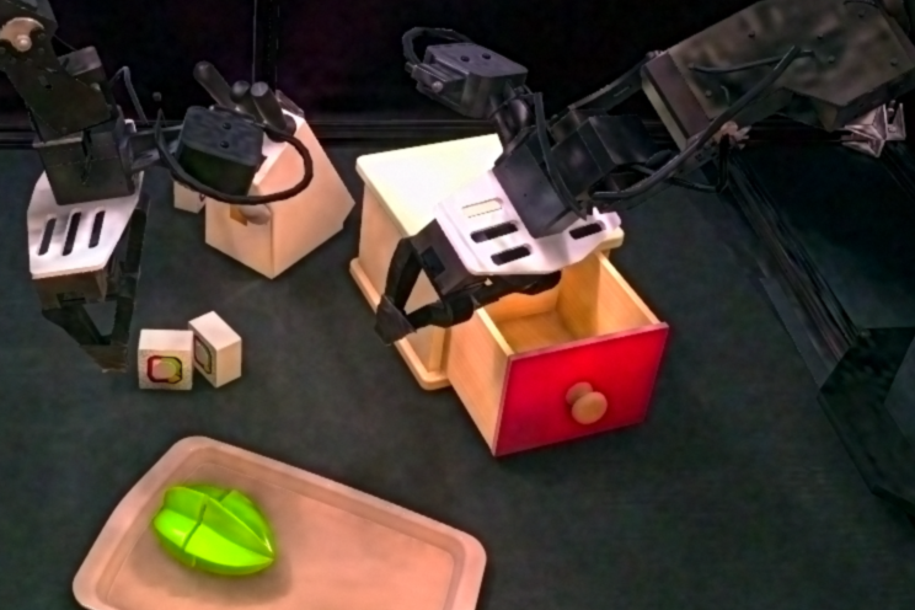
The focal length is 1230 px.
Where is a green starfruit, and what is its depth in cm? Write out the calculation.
Location: (181, 503)
Opposite edges: (169, 551), (200, 484)
Size in pixels = √((200 - 169)² + (551 - 484)²) = 74 px
Real size ≈ 4.3 cm
Distance = focal length · real size / size in pixels = 1230 · 4.3 / 74 = 71.5 cm
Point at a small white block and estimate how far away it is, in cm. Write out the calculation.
Location: (171, 348)
Opposite edges: (166, 329), (166, 388)
Size in pixels = 388 - 329 = 59 px
Real size ≈ 4.2 cm
Distance = focal length · real size / size in pixels = 1230 · 4.2 / 59 = 87.6 cm
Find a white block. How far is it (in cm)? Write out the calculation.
Location: (214, 348)
Opposite edges: (210, 312), (223, 384)
Size in pixels = √((223 - 210)² + (384 - 312)²) = 73 px
Real size ≈ 5.2 cm
Distance = focal length · real size / size in pixels = 1230 · 5.2 / 73 = 87.6 cm
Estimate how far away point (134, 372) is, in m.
0.89
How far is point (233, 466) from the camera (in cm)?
81.3
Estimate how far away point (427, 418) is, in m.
0.87
